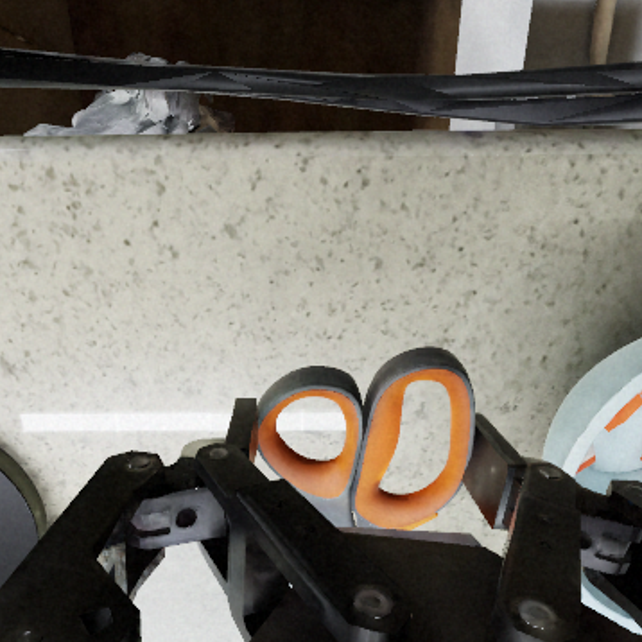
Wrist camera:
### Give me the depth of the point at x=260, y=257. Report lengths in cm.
The depth is 25.6 cm.

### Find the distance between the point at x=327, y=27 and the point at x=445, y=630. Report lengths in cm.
112.9 cm or so.

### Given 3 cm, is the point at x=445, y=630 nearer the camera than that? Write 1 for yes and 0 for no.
0

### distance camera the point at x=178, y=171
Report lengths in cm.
Maybe 24.2 cm.

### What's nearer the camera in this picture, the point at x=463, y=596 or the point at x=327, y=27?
Looks like the point at x=463, y=596.

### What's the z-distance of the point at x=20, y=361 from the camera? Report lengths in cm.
It's roughly 26.3 cm from the lens.

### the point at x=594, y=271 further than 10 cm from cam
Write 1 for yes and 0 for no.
1

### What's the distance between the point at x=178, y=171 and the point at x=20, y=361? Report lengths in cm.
Approximately 14.7 cm.

